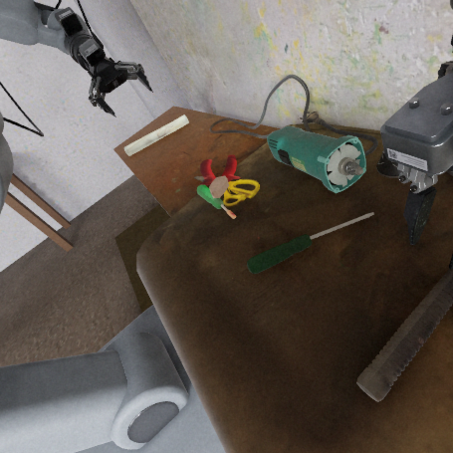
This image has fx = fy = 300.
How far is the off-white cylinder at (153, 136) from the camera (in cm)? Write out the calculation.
Real size ≈ 26.4 cm
Edge pixels: (125, 152), (187, 118)
Size in pixels = √((187 − 125)² + (152 − 118)²) = 71 px
Distance = focal length × real size / size in pixels = 300 × 26.4 / 71 = 111.5 cm
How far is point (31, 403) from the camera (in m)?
0.49
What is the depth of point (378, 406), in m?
0.27
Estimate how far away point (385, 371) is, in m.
0.26
